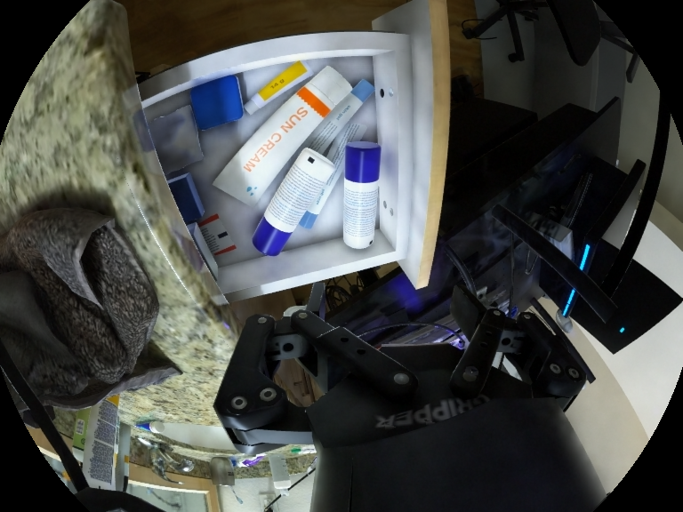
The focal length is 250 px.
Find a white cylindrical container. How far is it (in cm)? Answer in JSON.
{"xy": [306, 179], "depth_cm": 22.0}
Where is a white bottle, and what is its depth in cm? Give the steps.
Pixel: (357, 236)
Opposite edges: (344, 212), (375, 214)
Span in the image = √((375 - 344)² + (214 - 212)²) = 31 px
Actual span ≈ 3.5 cm
Distance from the camera = focal length × actual span / span in the image = 250 × 3.5 / 31 = 28.2 cm
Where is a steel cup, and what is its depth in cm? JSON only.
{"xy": [220, 470], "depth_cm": 52.9}
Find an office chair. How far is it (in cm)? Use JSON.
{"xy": [516, 36], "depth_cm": 60.9}
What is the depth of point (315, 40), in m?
0.13
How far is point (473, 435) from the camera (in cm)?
3.2
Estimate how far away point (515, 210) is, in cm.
37.1
